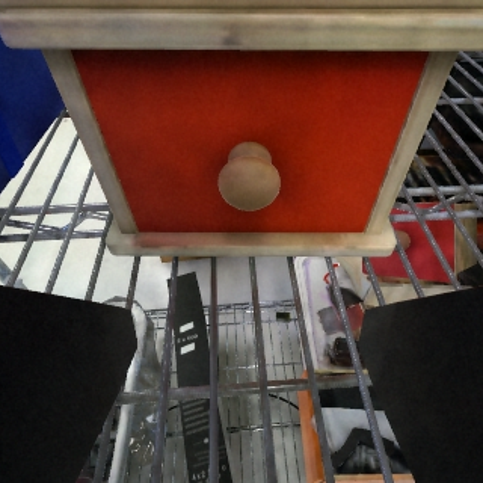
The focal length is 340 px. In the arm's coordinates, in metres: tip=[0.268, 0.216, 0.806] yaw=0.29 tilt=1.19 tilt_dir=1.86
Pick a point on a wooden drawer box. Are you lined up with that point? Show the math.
Wooden drawer box: at (192, 124)
Going straight down, the gripper lands: below the picture
Error right in the picture ≈ -0.022 m
Error up in the picture ≈ 0.080 m
Picture right, in the arm's axes = (cos(yaw), sin(yaw)) = (cos(0.29), sin(0.29)) = (0.958, 0.286)
Picture up, in the arm's axes = (-sin(yaw), cos(yaw)) = (-0.286, 0.958)
Move = error right · picture right + error up · picture up = -0.022 · (0.958, 0.286) + 0.080 · (-0.286, 0.958) = (-0.044, 0.070) m
New position = tip + move = (0.268, 0.216) + (-0.044, 0.070) = (0.224, 0.286) m
Distance to move = √((-0.044)² + 0.070²) = 0.083 m
Lined up (within 0.02 m)? 0.083 ≥ 0.02, so no
